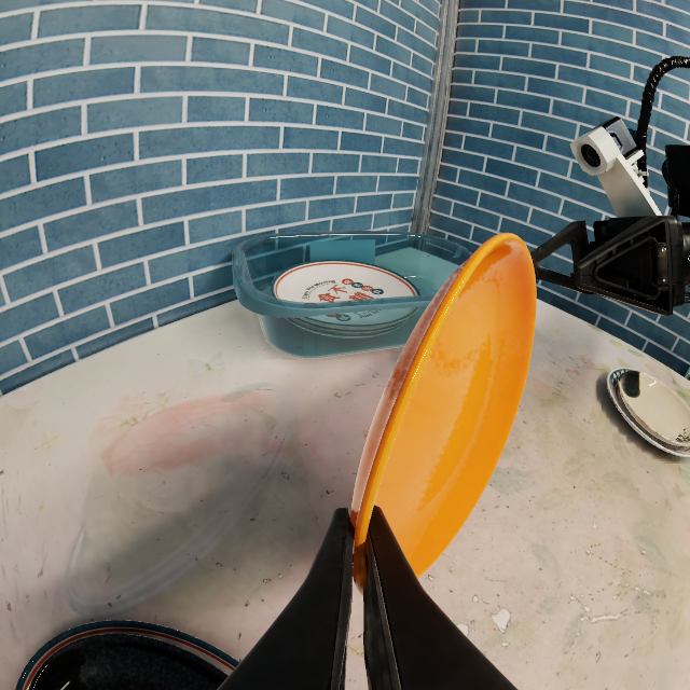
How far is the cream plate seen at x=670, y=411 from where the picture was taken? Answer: Roughly 13.3 in.
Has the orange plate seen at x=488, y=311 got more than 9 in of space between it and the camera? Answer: No.
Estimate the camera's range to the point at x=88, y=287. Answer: Roughly 13.5 in.
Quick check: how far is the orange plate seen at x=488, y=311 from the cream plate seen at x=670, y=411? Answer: Roughly 18.1 in.
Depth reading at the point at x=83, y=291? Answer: Roughly 13.3 in.
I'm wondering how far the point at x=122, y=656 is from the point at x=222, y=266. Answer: Roughly 18.8 in.
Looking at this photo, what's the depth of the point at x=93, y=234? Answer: Roughly 12.5 in.
